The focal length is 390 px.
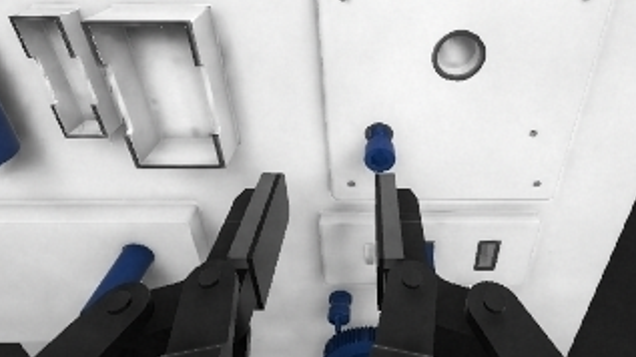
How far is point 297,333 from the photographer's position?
0.969 feet

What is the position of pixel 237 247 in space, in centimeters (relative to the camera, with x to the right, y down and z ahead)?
(-1.9, 1.6, 11.3)

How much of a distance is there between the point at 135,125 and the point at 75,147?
5.1cm

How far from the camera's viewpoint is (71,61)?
0.18 m

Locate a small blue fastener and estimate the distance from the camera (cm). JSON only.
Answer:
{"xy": [374, 157], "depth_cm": 16.3}

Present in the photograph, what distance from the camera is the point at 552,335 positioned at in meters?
0.27

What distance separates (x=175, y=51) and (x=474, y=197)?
0.15 m

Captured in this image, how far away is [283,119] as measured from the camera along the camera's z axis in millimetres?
184

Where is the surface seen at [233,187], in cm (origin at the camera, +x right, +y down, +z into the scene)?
(-3.9, 0.0, 21.5)

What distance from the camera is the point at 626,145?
168 mm

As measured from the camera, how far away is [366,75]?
0.15 meters

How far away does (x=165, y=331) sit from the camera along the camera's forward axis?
0.339 feet

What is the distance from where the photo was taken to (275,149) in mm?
196
